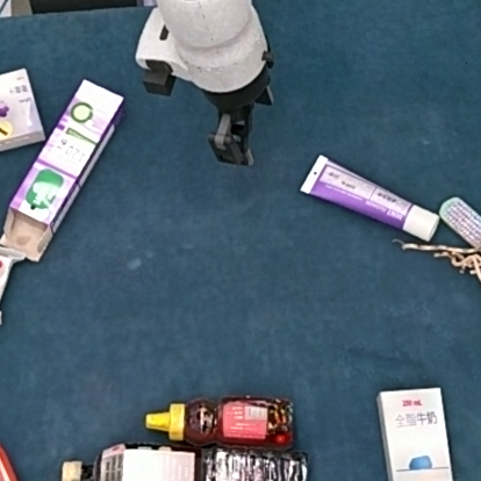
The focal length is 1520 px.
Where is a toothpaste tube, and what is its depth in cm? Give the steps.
Pixel: (328, 177)
Endpoints: (311, 173), (405, 220)
Span in pixels = √((405 - 311)² + (220 - 173)²) = 105 px
Physical span ≈ 12.9 cm
Depth = focal length × physical span / span in pixels = 1520 × 12.9 / 105 = 186.7 cm
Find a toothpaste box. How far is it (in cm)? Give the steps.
Pixel: (47, 180)
Endpoints: (14, 249), (107, 90)
Span in pixels = √((107 - 14)² + (249 - 90)²) = 184 px
Physical span ≈ 22.1 cm
Depth = focal length × physical span / span in pixels = 1520 × 22.1 / 184 = 182.6 cm
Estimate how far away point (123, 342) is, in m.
1.76
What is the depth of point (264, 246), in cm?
181.0
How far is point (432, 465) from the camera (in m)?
1.67
